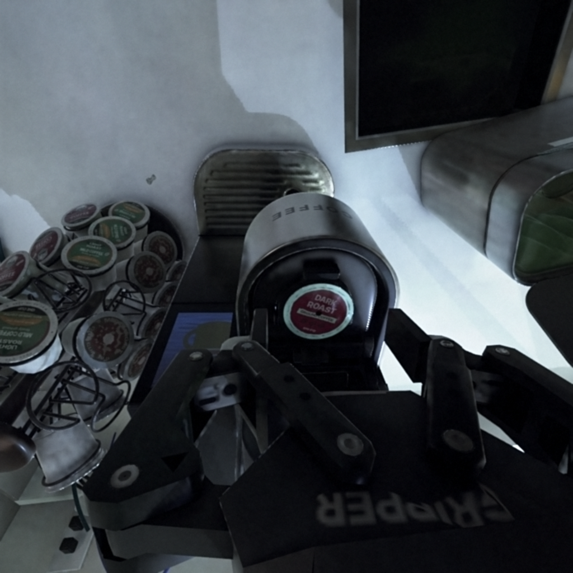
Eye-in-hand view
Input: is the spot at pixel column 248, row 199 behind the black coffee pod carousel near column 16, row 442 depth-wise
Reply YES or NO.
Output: YES
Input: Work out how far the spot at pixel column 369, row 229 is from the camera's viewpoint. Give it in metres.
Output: 0.510
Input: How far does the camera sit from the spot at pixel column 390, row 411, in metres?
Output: 0.090
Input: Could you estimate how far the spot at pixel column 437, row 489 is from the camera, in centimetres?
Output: 6.6
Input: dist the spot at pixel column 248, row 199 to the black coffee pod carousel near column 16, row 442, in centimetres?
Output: 34.7
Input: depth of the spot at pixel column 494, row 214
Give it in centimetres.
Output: 31.1
